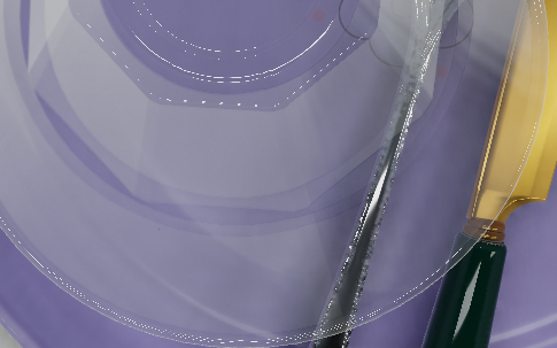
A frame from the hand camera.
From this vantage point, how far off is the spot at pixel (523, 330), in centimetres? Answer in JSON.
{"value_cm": 30.3}
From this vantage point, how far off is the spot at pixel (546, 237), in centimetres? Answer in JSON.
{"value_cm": 29.8}
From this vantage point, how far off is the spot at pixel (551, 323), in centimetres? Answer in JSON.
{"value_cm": 30.3}
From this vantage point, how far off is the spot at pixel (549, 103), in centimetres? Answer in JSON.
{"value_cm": 26.9}
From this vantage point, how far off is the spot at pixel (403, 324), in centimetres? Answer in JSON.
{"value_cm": 30.3}
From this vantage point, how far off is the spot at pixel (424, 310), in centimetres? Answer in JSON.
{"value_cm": 30.2}
